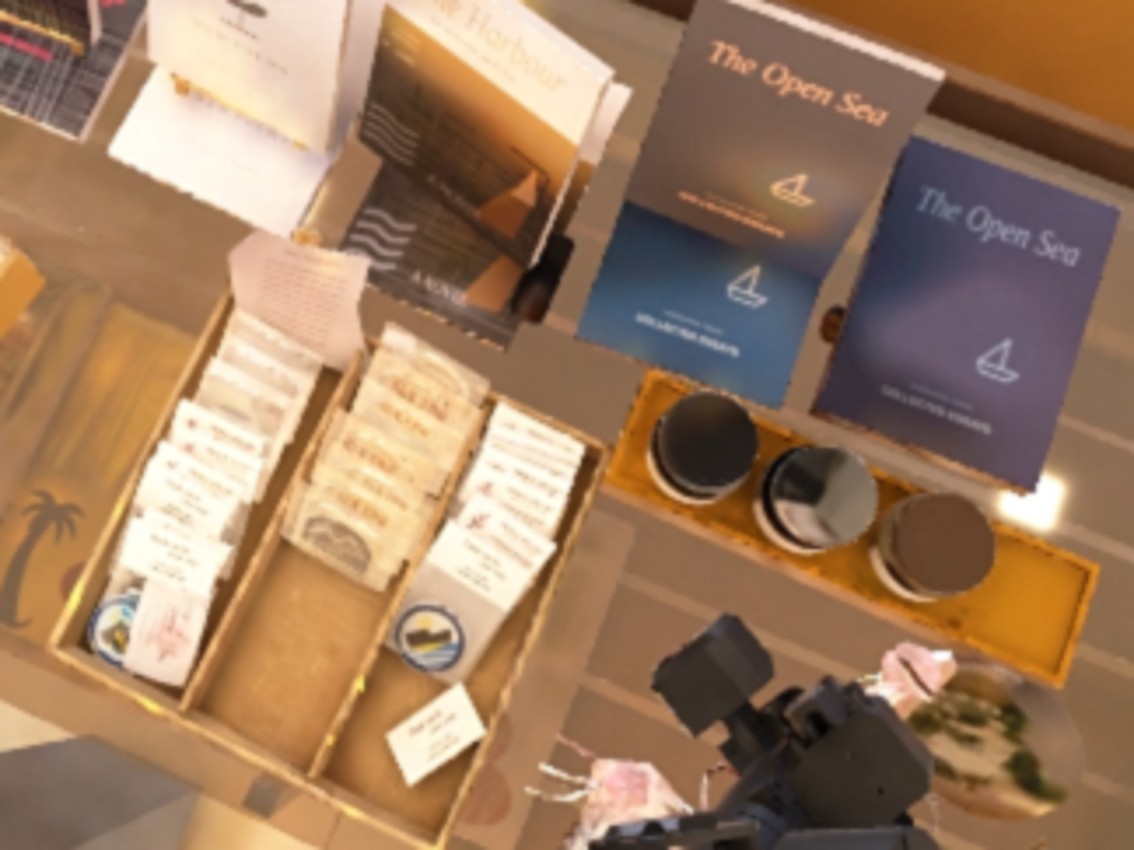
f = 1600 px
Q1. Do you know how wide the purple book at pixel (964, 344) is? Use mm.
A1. about 148 mm

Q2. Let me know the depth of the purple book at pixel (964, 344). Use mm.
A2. about 1039 mm

